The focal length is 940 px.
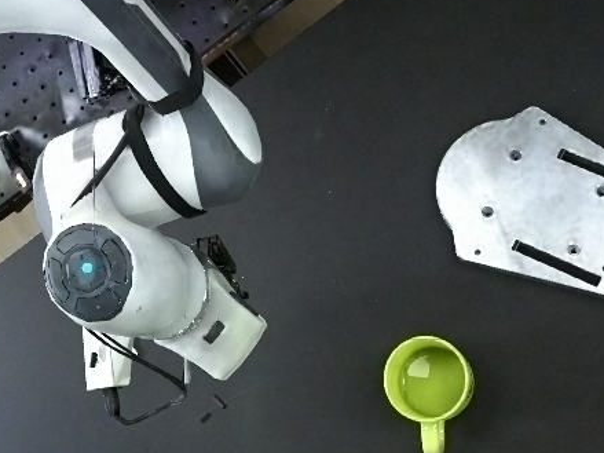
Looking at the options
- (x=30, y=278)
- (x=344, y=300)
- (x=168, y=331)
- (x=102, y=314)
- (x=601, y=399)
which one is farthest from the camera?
(x=30, y=278)

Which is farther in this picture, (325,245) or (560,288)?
(325,245)

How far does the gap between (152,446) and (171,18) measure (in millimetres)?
533

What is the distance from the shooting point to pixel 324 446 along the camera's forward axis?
1052mm

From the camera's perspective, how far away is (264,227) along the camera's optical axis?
3.678ft

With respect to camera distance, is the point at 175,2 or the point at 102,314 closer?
the point at 102,314

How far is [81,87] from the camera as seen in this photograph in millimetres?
1165

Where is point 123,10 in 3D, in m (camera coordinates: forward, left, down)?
(0.621, 0.119, -0.144)

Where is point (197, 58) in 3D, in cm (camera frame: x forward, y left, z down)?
(69.6, 7.8, -12.5)

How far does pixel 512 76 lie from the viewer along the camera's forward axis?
3.564ft

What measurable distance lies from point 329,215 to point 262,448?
0.281 meters

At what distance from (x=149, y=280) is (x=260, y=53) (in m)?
1.395

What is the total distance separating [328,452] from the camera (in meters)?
1.050

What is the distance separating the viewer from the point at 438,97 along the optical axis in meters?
1.102

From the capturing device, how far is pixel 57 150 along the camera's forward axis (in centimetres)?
72.8

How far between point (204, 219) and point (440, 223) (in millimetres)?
286

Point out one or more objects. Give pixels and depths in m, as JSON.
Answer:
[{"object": "silver metal plate", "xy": [557, 212], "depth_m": 1.023}, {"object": "yellow green mug", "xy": [425, 375], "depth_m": 1.031}]

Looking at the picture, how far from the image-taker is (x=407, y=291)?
1065 millimetres
